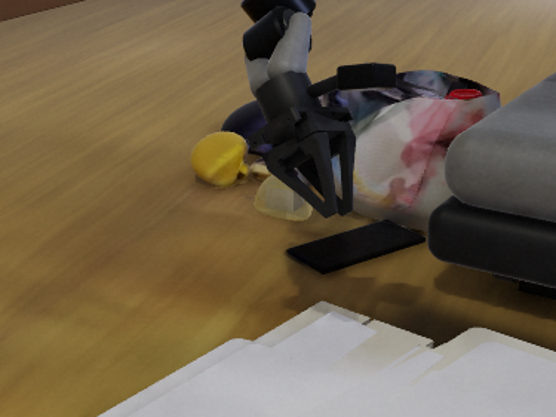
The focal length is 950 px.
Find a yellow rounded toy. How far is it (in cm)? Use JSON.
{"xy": [218, 163], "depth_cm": 145.5}
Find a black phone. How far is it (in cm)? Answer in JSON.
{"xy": [374, 235], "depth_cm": 124.6}
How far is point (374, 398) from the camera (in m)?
0.89
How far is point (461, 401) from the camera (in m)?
0.88
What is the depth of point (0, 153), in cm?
169.5
